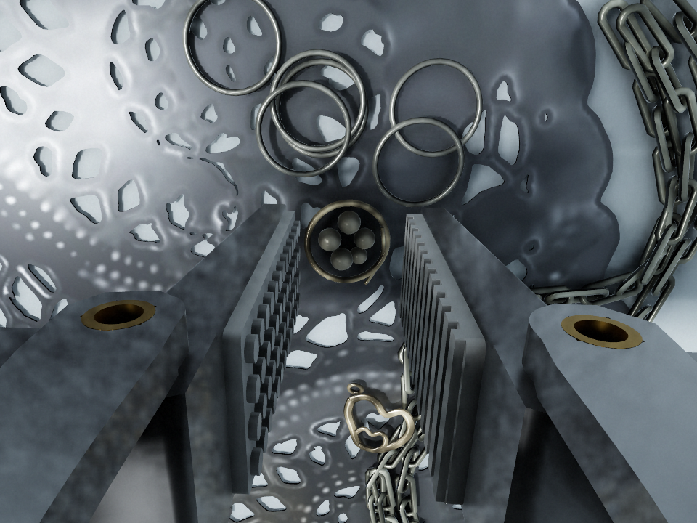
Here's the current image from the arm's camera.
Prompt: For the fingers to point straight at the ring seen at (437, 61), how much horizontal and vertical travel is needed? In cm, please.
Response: Right: 1.8 centimetres; up: 3.9 centimetres

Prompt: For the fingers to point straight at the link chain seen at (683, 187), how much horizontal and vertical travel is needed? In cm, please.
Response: Right: 7.6 centimetres; up: 1.2 centimetres

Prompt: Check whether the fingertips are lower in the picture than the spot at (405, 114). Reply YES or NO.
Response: YES

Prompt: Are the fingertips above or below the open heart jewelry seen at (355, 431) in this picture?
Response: Above

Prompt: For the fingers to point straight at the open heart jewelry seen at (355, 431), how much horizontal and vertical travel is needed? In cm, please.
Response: Right: 0.2 centimetres; down: 5.6 centimetres

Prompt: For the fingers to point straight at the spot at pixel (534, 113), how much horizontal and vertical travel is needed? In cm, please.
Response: Right: 4.1 centimetres; up: 2.8 centimetres

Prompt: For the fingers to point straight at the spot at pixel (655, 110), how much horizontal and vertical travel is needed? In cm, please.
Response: Right: 6.8 centimetres; up: 2.9 centimetres

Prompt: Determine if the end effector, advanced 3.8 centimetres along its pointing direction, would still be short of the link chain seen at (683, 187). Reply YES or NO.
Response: NO

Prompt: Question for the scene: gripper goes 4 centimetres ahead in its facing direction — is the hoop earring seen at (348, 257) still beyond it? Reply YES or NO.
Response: NO

